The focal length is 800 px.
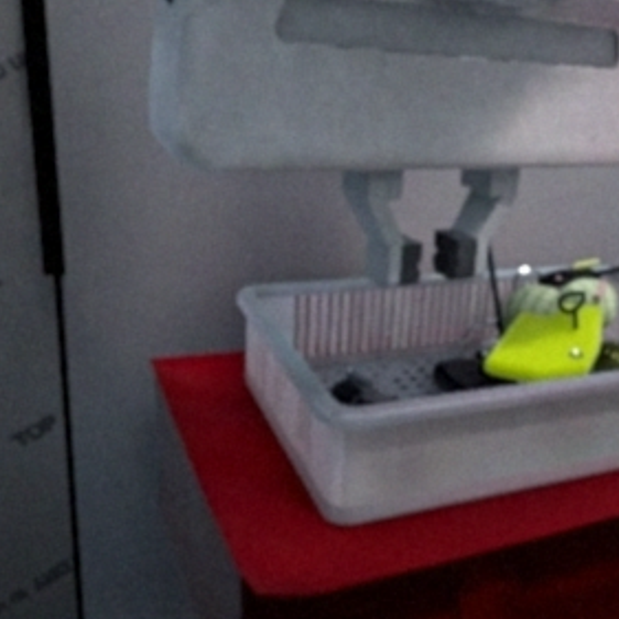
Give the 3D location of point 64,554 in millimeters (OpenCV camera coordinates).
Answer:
(-133, 139, 490)

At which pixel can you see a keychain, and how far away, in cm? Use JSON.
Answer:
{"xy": [527, 344], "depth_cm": 37.4}

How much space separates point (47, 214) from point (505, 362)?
0.231 m

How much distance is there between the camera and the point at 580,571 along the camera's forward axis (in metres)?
0.332

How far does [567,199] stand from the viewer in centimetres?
51.4

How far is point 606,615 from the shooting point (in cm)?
33.7

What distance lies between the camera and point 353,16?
252 millimetres

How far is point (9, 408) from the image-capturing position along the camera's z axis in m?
0.453

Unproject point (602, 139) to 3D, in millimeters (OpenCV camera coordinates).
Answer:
(119, -69, 306)

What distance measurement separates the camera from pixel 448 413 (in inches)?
11.64

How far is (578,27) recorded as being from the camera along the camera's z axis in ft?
0.945

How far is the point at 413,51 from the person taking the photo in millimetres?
264
